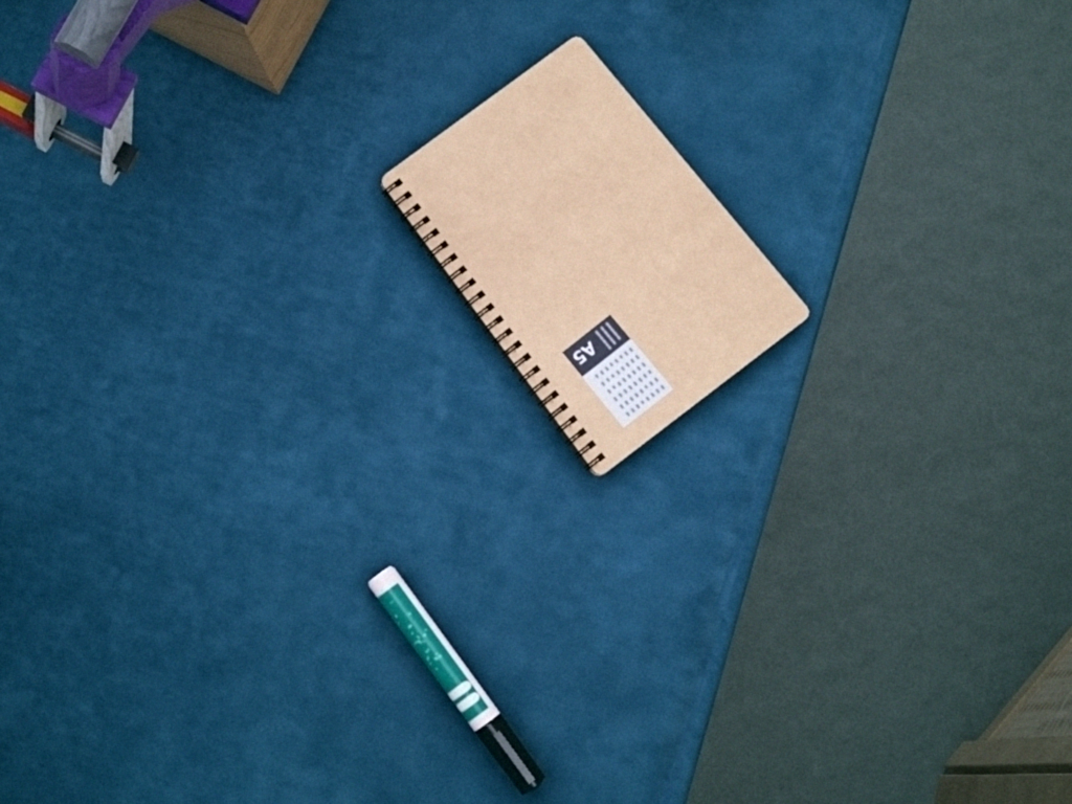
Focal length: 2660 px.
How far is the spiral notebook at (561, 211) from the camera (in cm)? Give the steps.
True span ≈ 21.0 cm
Opposite edges: (480, 105), (703, 397)
Span in the image = √((703 − 480)² + (397 − 105)²) = 367 px
Depth = focal length × true span / span in the image = 2660 × 21.0 / 367 = 152.2 cm
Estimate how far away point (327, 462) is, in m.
1.489
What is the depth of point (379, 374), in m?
1.499
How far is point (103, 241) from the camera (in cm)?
149.3
